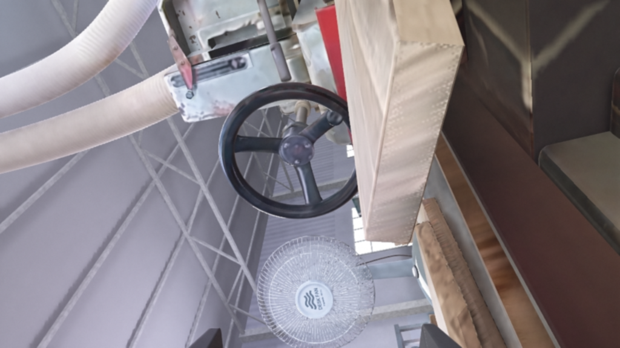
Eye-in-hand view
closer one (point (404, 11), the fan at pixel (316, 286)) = point (404, 11)
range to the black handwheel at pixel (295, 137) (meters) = 0.618
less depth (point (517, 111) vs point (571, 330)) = point (571, 330)
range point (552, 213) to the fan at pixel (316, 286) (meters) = 1.074
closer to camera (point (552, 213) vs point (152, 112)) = point (552, 213)
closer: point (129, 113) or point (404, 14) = point (404, 14)
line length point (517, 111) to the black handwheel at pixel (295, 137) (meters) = 0.440
